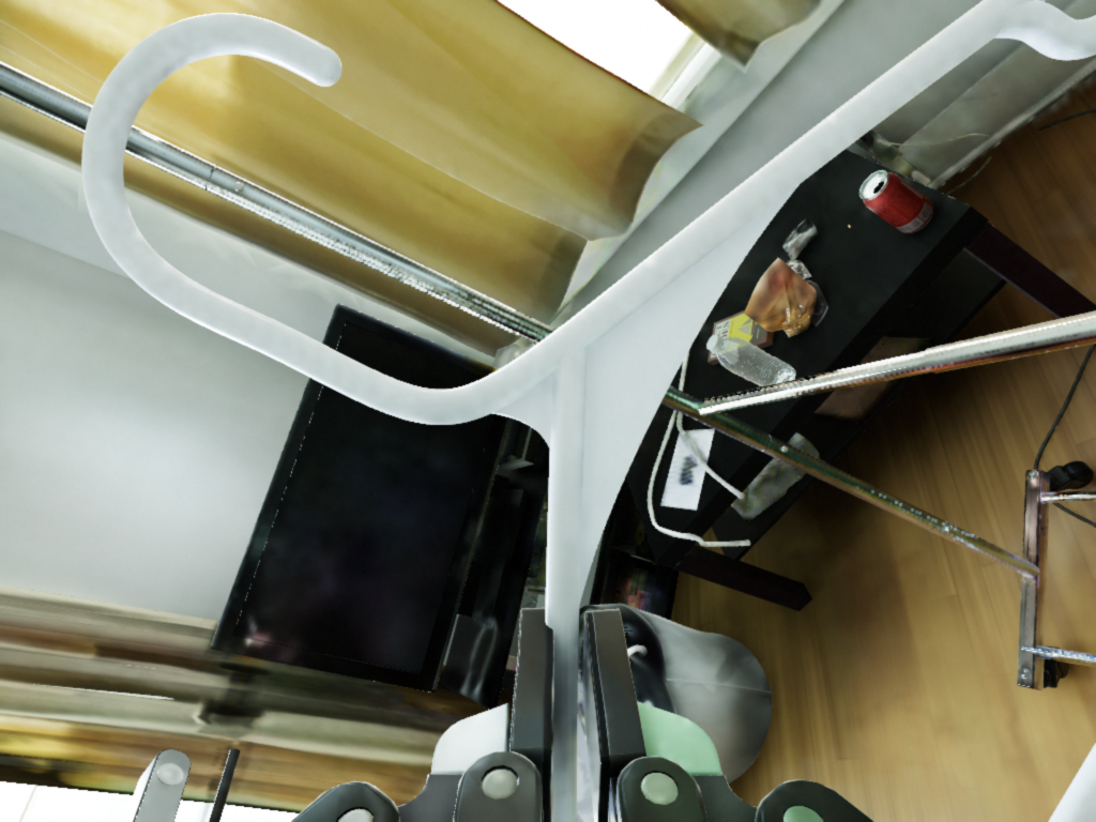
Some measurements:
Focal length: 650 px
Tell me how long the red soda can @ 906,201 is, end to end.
131 mm.
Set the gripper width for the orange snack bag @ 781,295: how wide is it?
127 mm.
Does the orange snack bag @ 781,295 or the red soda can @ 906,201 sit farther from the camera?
The orange snack bag.
